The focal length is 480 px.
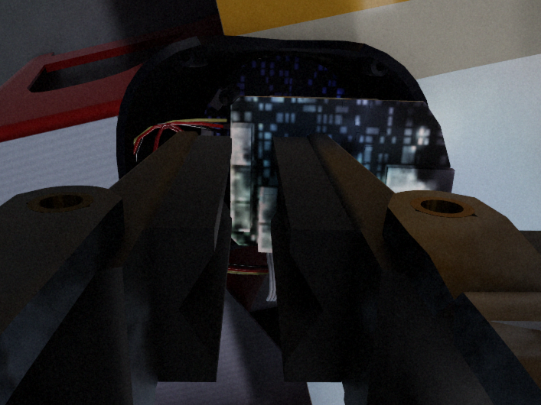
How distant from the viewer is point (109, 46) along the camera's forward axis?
0.767m

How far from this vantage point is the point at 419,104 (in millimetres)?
104

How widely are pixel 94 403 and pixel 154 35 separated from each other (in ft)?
2.624

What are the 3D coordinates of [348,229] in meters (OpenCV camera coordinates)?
(0.009, 0.003, 0.057)

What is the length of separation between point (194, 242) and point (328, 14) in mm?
137

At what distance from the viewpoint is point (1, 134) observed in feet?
1.502

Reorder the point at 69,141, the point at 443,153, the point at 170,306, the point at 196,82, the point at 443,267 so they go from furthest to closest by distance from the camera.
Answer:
the point at 69,141, the point at 196,82, the point at 443,153, the point at 170,306, the point at 443,267

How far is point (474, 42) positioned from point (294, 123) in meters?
0.104

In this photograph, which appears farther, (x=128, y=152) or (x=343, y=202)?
(x=128, y=152)

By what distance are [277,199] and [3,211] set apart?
0.074 metres

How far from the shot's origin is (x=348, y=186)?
69mm

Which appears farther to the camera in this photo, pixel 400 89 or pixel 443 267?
pixel 400 89

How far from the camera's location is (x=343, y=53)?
5.68 inches

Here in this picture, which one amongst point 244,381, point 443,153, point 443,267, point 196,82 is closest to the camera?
point 443,267

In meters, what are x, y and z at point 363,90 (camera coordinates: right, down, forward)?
(0.033, -0.040, 0.173)

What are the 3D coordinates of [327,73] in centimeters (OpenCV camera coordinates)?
(1.9, -4.3, 15.9)

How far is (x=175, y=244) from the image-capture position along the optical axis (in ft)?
0.184

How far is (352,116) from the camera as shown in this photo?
10.5 cm

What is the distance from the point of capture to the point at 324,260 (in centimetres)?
5.8

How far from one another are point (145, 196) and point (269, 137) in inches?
1.96

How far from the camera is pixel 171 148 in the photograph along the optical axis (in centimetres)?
8.9

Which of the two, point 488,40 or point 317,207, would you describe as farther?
point 488,40

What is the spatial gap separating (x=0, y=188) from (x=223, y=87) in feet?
1.296
